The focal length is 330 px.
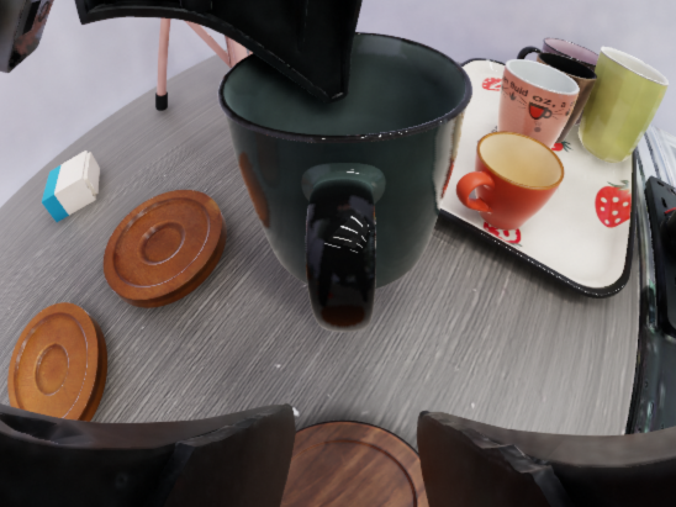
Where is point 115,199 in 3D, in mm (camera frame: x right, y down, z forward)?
(-231, -49, 287)

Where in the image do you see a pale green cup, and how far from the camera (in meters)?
[622,106], 0.210 meters

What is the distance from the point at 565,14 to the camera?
1.029 feet

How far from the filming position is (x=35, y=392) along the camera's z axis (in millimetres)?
157

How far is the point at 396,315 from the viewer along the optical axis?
7.84 inches

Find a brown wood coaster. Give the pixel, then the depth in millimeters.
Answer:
(173,228), 248 millimeters

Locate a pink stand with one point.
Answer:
(159, 104)

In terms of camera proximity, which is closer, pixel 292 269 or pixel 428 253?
pixel 292 269

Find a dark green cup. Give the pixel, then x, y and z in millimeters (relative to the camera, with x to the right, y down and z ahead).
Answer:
(350, 197), at (3, -12, 73)

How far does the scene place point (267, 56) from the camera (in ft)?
0.359

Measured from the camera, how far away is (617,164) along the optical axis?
26.6 centimetres

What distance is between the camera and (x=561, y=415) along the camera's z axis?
14.7 cm

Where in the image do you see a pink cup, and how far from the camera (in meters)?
[531, 98], 0.204 meters

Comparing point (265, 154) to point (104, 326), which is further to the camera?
point (104, 326)

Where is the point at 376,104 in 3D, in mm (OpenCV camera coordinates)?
(19, -74, 152)

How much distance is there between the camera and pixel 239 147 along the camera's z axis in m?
0.098

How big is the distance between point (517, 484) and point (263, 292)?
0.200 metres

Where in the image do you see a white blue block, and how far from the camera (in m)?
(69, 200), 0.269 m

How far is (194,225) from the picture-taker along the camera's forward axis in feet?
0.799

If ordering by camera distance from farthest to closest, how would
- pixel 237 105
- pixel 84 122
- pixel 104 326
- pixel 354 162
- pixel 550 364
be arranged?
pixel 84 122
pixel 104 326
pixel 550 364
pixel 237 105
pixel 354 162

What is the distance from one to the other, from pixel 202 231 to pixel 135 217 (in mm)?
75

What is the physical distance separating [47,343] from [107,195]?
0.563 ft

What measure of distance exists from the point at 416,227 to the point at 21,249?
0.409 metres
